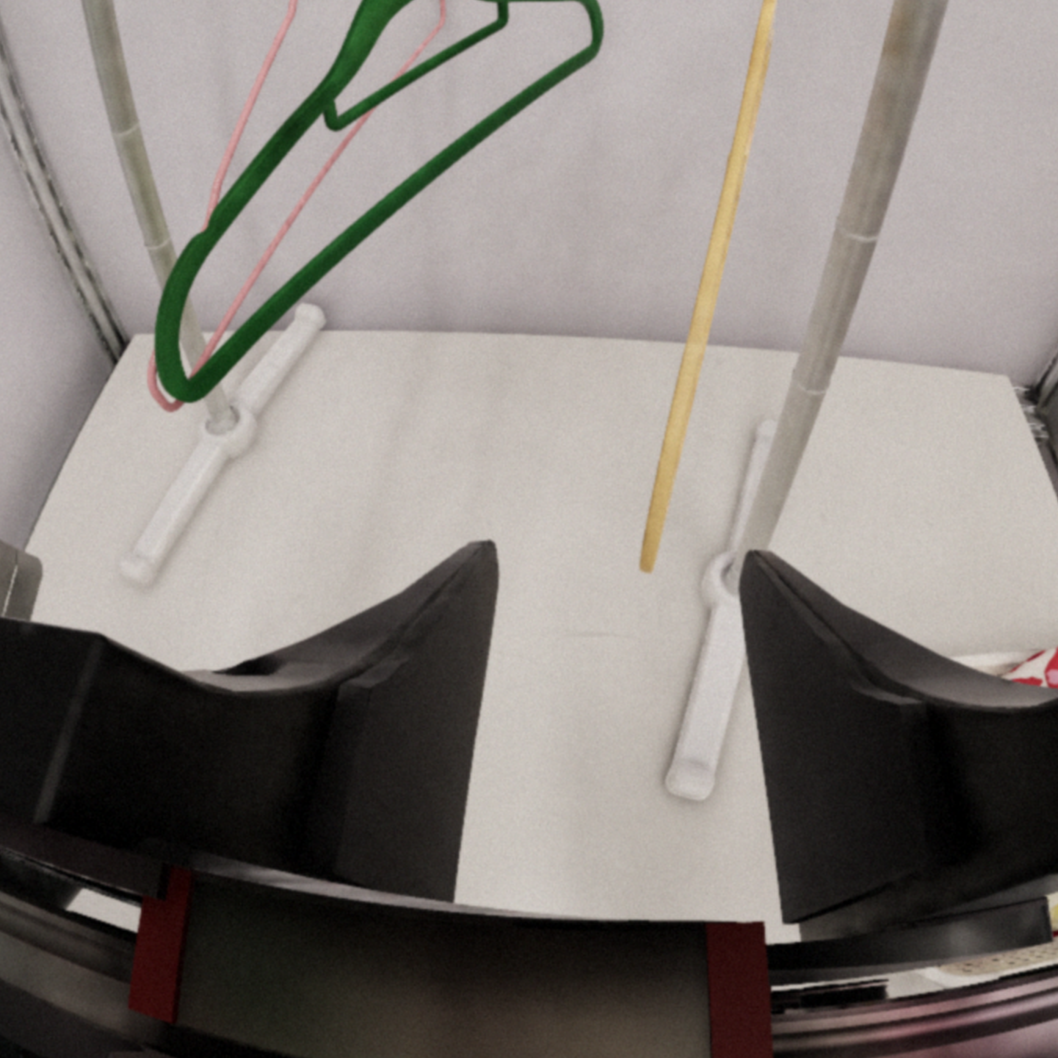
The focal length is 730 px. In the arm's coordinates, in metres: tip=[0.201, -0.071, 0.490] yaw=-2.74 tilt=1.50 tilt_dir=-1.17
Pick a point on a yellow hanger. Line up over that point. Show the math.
Yellow hanger: pixel (692, 370)
Going straight down, the gripper lands at: (587, 836)
Offset right in the image: about 0.021 m
Offset up in the image: about 0.078 m
Image right, in the arm's axes = (cos(yaw), sin(yaw)) = (cos(-2.74), sin(-2.74)) = (-0.920, -0.391)
Image up, in the arm's axes = (-sin(yaw), cos(yaw)) = (0.391, -0.920)
Move = offset right * image right + offset up * image up = 0.021 * (-0.920, -0.391) + 0.078 * (0.391, -0.920) = (0.011, -0.080) m
Target = tip + move = (0.201, -0.071) + (0.011, -0.080) = (0.212, -0.151) m
Length of the move = sqrt(0.011^2 + (-0.080)^2) = 0.081 m
Lined up before the move (within 0.02 m)? 0.081 >= 0.02, so no
